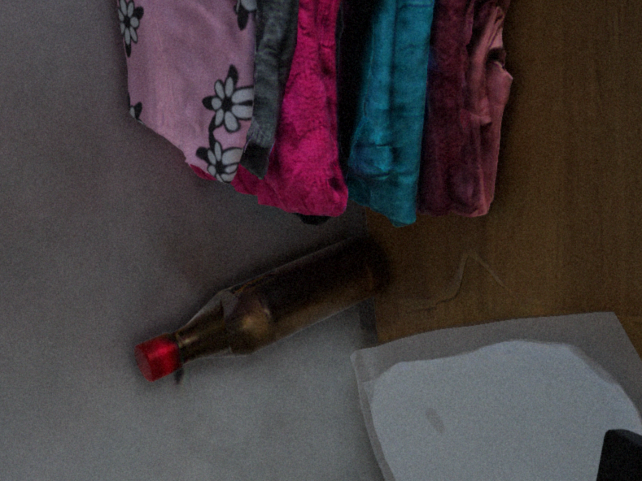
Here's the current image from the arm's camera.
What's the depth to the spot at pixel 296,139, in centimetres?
45.4 centimetres
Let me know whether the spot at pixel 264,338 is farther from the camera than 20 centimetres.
yes
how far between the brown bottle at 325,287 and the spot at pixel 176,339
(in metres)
0.132 metres
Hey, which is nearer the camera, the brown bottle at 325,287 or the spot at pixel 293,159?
the spot at pixel 293,159
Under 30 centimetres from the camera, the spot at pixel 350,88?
no
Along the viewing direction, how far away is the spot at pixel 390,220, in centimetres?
51.1 centimetres
